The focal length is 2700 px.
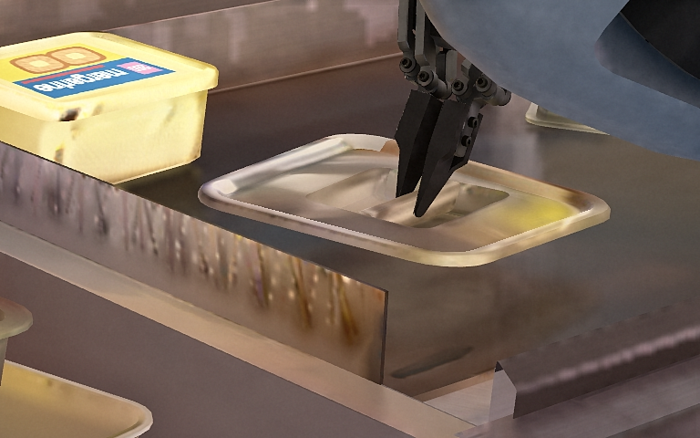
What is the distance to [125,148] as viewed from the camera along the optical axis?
1.446 meters

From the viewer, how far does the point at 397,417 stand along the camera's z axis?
3.752 feet

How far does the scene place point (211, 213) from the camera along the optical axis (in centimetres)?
142.0

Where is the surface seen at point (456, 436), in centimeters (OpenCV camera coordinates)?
(4.4, 9.1, 112.7)

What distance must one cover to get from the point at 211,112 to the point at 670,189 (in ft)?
0.919

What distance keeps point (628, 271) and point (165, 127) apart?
27.1cm

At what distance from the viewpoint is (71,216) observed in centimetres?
131.6

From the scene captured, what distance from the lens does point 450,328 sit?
127.8 centimetres

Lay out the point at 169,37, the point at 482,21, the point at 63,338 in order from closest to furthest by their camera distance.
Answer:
the point at 482,21
the point at 63,338
the point at 169,37

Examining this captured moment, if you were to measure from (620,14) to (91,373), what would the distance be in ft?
1.822

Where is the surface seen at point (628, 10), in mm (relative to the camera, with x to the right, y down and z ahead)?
(79, -59, 770)

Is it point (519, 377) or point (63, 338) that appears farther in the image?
point (63, 338)

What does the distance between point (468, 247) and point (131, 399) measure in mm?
176

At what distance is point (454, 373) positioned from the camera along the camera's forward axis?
4.016 feet

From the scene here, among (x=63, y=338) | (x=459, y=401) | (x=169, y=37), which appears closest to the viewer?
(x=459, y=401)

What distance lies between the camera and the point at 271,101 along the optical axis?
1626 millimetres

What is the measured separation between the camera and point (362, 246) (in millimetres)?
1283

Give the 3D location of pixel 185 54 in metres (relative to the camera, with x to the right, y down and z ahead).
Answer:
(-0.098, -0.098, 1.618)

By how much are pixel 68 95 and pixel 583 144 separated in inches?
12.83

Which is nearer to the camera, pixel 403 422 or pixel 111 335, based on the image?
pixel 403 422

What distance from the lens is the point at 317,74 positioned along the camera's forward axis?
1689 mm

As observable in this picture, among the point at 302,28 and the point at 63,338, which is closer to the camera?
the point at 63,338

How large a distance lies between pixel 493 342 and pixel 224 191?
0.173 meters
